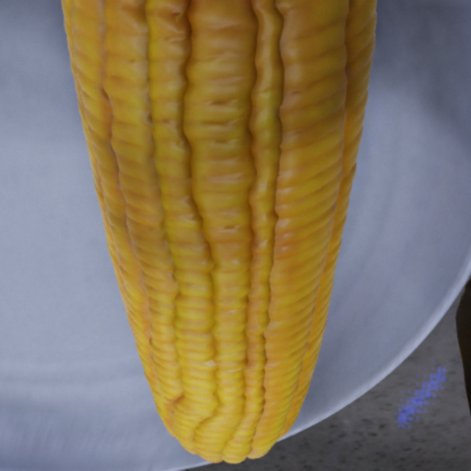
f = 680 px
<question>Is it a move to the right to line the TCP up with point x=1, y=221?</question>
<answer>No</answer>
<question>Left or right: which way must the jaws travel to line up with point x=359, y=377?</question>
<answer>To reach point x=359, y=377, the hand has to go right.</answer>
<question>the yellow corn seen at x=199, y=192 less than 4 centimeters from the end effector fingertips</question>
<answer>Yes</answer>
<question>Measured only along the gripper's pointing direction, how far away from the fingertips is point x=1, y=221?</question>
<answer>The along-axis distance from the fingertips to point x=1, y=221 works out to 5.5 centimeters.</answer>
